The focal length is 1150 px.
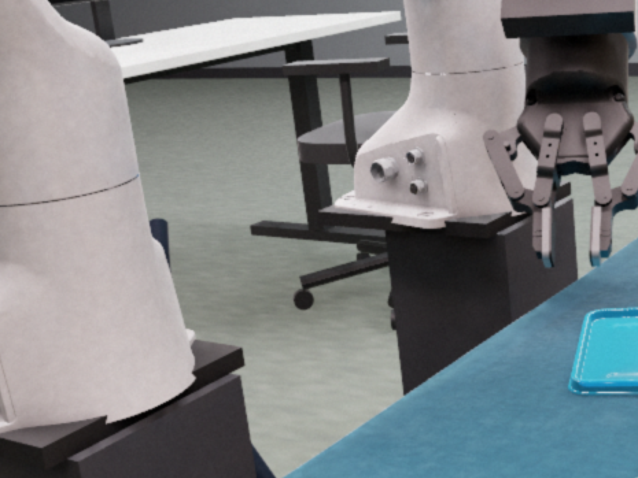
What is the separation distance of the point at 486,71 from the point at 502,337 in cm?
35.4

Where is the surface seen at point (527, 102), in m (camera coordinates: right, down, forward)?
(0.151, -0.100, 0.829)

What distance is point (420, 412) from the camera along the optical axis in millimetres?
698

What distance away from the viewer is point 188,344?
2.655 feet

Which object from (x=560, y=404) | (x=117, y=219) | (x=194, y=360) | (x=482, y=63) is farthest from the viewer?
(x=482, y=63)

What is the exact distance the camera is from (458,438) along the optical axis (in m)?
0.655

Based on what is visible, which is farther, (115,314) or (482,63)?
(482,63)

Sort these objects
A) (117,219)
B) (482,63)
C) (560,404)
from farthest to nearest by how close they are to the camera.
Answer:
(482,63), (117,219), (560,404)

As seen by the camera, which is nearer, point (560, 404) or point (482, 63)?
point (560, 404)

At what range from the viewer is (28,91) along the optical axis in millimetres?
693

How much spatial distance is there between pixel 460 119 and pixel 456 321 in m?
0.200

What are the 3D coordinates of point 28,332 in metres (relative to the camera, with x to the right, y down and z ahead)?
(-0.173, 0.057, 0.722)

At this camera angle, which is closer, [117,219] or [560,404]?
[560,404]

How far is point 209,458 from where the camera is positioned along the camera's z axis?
31.05 inches

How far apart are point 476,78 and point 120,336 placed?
48.0 cm

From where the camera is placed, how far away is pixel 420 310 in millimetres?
1159

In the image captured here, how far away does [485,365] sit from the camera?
2.488 ft

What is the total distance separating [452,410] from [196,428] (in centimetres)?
18.2

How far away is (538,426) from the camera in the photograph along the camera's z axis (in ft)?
2.151

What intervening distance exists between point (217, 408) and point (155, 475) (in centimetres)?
6.4

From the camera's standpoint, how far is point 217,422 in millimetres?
792

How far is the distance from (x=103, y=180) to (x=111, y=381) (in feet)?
0.408

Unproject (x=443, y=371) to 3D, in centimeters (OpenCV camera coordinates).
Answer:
(8.2, 8.8, 75.7)
